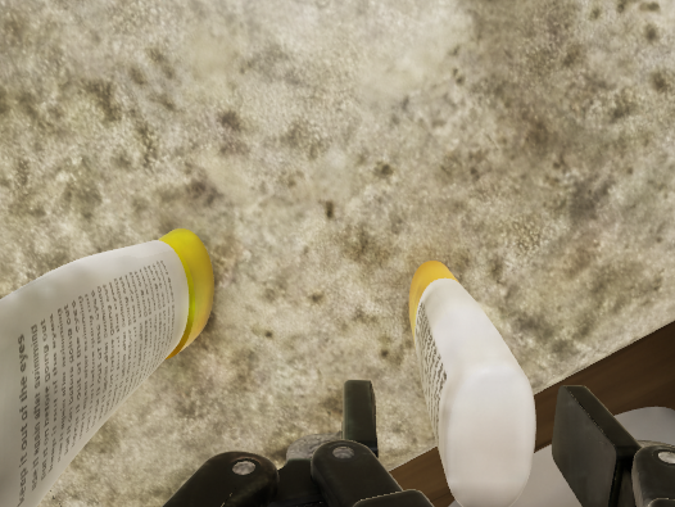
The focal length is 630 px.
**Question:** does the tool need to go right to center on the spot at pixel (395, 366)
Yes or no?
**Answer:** no

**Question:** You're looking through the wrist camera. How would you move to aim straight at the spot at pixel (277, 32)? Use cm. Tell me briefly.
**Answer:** I'd say 5.6 cm to the left and 10.6 cm up.

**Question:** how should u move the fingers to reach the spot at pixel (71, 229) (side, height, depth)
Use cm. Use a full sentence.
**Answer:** Shift 14.1 cm to the left, 3.4 cm up and 9.5 cm forward.

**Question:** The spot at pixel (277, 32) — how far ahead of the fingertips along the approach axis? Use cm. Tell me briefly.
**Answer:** 9.4 cm in the pointing direction.

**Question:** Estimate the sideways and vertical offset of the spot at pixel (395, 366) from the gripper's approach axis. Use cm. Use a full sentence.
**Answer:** Move the gripper 1.0 cm to the left and 2.5 cm down.

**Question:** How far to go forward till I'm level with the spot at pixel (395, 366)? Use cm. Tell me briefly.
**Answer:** Roughly 9.7 cm.

